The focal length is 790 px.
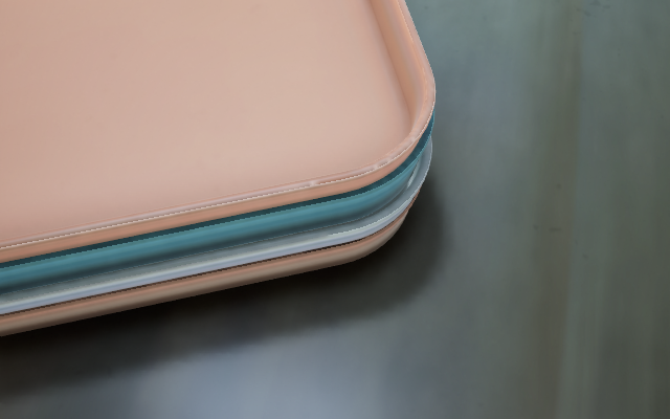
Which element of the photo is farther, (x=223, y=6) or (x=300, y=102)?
(x=223, y=6)

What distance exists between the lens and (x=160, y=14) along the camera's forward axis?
0.766 feet

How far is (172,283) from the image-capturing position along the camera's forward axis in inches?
7.84

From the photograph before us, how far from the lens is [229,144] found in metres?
0.206

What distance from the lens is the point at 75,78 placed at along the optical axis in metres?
0.219

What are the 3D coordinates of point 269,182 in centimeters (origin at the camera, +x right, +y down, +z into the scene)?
(-1.6, -0.7, 19.9)

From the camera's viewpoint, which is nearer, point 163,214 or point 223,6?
point 163,214

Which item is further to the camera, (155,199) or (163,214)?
(155,199)

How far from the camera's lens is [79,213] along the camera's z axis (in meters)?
0.194

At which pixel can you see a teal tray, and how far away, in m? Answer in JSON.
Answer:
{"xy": [202, 240], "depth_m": 0.190}

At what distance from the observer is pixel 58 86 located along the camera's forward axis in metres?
0.218

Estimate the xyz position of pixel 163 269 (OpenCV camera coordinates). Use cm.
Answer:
(-4.1, 1.4, 19.1)

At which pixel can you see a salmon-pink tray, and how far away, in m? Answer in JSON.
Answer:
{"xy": [34, 320], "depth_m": 0.201}

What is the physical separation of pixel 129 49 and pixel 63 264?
7.2 centimetres

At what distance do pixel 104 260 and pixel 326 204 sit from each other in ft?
0.177

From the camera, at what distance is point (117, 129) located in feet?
0.685

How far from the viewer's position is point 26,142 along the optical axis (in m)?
0.207

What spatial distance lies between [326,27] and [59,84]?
76 millimetres

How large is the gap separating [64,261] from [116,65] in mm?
66
